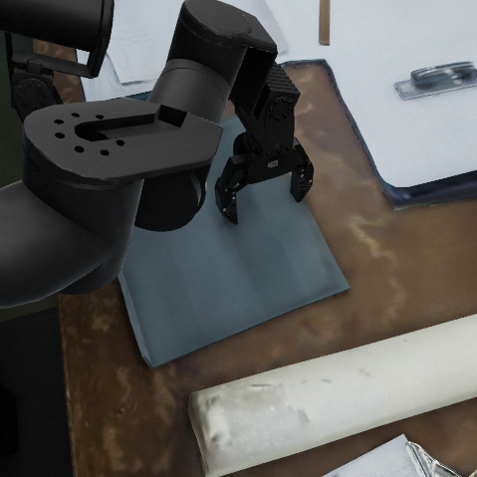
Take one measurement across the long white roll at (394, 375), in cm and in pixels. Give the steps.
Real size ≈ 9.2 cm
Endpoints: (384, 339), (406, 418)
Size in the image = √((406 - 384)² + (418 - 339)²) = 82 px
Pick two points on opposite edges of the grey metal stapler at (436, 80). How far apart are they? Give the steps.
Real size ≈ 4.9 cm
Endpoints: (434, 66), (439, 93)
Size in the image = √((439 - 434)² + (93 - 66)²) = 27 px
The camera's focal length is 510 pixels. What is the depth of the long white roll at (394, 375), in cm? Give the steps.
Distance = focal length · real size / size in the image = 510 · 9.2 / 82 = 57.2 cm
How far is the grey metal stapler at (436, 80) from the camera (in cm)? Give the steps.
Distance = focal length · real size / size in the image = 510 · 4.9 / 27 = 92.6 cm
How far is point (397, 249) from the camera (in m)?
0.77
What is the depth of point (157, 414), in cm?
64.0
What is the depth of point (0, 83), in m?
2.22
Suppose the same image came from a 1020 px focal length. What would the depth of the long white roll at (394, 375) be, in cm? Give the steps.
Distance = focal length · real size / size in the image = 1020 · 9.2 / 82 = 114.4 cm
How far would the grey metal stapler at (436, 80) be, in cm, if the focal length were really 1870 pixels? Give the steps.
Distance = focal length · real size / size in the image = 1870 · 4.9 / 27 = 339.4 cm
